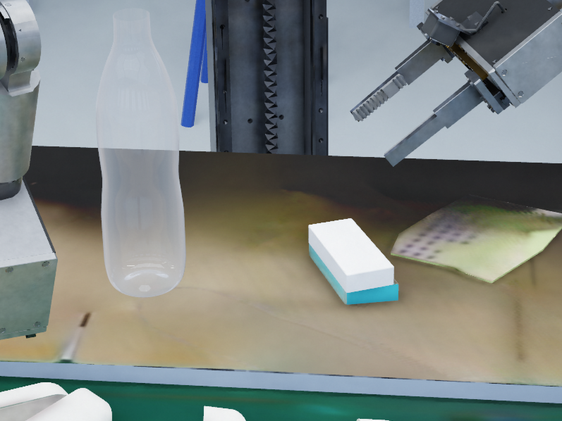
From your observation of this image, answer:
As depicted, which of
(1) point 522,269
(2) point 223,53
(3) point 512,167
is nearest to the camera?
(1) point 522,269

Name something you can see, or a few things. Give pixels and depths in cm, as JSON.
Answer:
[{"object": "clear bottle", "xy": [156, 230], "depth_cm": 137.2}, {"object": "white block", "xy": [375, 269], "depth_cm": 137.7}]

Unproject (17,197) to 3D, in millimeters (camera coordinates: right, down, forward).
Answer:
(-186, -9, 1088)

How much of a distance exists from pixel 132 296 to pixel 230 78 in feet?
1.694

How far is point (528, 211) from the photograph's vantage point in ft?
5.101

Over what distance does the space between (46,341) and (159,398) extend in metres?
0.121

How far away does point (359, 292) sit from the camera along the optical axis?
1390 millimetres

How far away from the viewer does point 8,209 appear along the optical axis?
107.8cm

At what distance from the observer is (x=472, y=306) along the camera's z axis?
1387 mm

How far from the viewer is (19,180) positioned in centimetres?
108.3

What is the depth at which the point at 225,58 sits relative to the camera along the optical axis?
1.812 m

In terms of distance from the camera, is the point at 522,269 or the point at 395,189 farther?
the point at 395,189

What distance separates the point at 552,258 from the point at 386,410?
0.285 meters

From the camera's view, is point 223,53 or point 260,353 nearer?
point 260,353

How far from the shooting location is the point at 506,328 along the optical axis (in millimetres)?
1351

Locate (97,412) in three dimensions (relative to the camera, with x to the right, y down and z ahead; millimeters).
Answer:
(-145, 160, 1221)

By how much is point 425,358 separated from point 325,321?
106mm

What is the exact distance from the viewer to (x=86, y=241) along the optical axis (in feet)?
4.964
